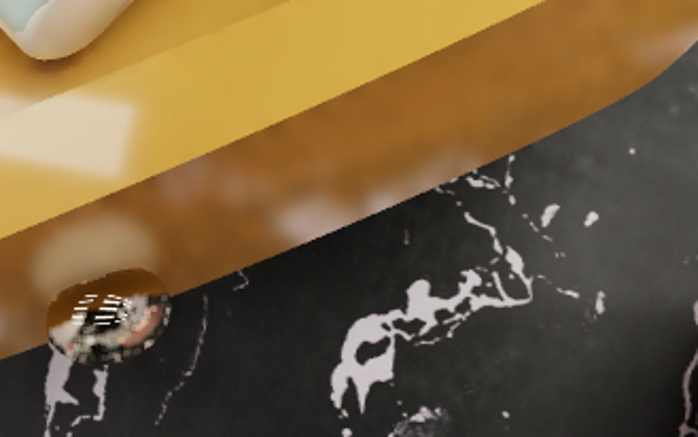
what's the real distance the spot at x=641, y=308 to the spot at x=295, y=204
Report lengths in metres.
0.151
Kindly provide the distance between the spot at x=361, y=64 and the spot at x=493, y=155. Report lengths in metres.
0.079
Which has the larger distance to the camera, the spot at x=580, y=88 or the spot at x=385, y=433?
spot at x=385, y=433
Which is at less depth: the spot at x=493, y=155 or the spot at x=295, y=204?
spot at x=295, y=204
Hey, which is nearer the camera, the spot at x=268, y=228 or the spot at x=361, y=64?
spot at x=361, y=64
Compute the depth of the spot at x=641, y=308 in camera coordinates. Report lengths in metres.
0.291
